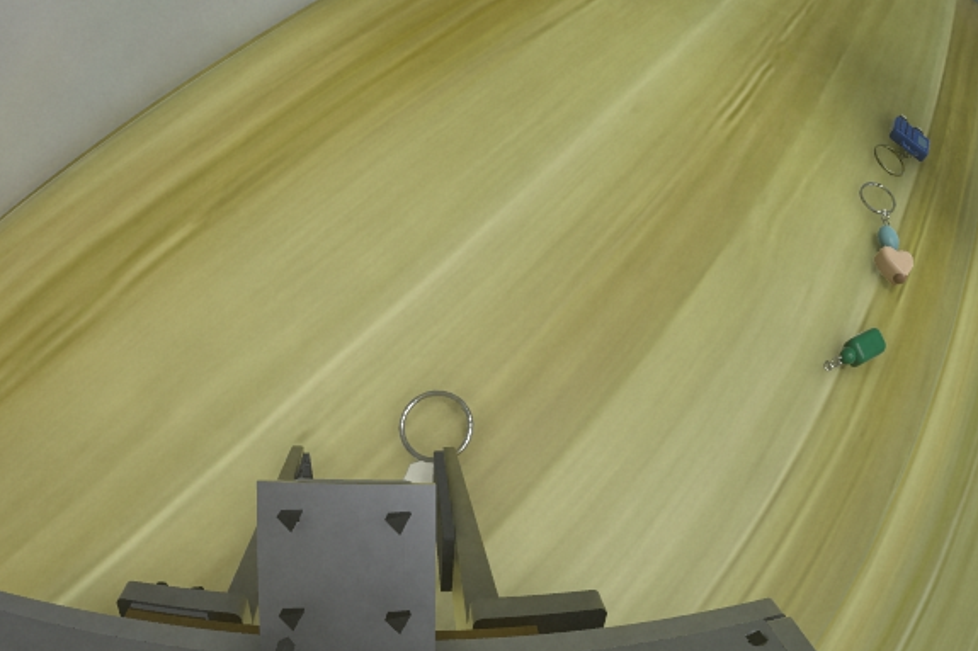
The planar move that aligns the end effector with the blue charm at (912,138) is 32 centimeters to the right and 12 centimeters up.
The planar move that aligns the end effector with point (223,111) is 8 centimeters to the left and 12 centimeters up.
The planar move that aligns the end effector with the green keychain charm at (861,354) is 21 centimeters to the right and 2 centimeters up.
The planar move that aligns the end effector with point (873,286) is 24 centimeters to the right and 4 centimeters up.
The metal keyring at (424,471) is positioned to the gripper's right.
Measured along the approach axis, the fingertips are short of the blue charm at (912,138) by 12 centimeters.
